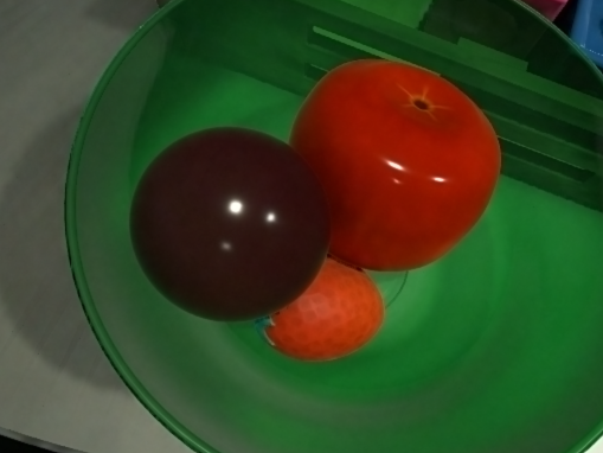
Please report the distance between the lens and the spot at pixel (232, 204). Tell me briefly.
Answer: Roughly 8.7 cm.
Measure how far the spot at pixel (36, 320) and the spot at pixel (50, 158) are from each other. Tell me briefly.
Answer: The distance is about 7.5 cm.
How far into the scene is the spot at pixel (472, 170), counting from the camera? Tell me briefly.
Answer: I'd say 10.8 cm.
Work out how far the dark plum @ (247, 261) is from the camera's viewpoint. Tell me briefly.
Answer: Depth: 8.8 cm.
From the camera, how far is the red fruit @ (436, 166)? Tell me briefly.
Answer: About 10.4 cm from the camera.
